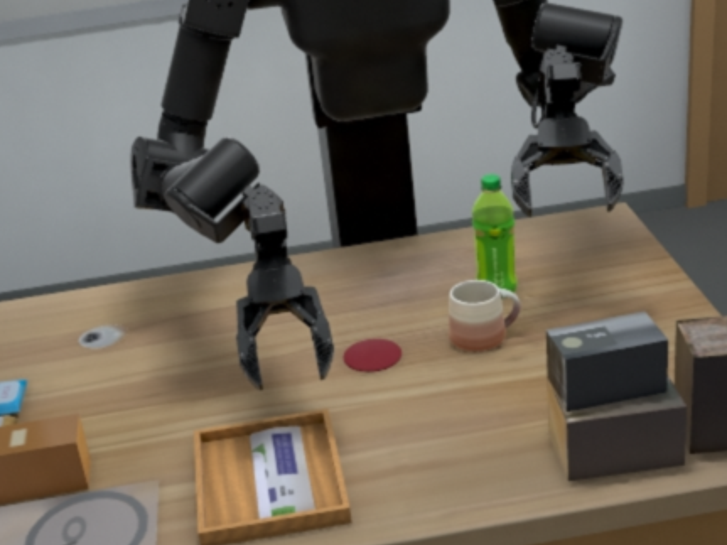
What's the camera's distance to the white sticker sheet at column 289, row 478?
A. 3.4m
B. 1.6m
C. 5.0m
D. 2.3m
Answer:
B
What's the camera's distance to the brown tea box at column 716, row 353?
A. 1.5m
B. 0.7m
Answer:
A
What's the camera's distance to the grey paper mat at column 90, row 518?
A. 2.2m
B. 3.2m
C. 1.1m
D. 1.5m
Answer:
D
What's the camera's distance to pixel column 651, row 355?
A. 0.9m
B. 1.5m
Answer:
B
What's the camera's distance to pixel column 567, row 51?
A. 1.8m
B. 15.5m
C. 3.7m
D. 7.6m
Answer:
A
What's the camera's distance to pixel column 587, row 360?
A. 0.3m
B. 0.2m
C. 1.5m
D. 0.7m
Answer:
C
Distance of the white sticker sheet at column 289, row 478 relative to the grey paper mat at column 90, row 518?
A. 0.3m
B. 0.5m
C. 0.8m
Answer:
A
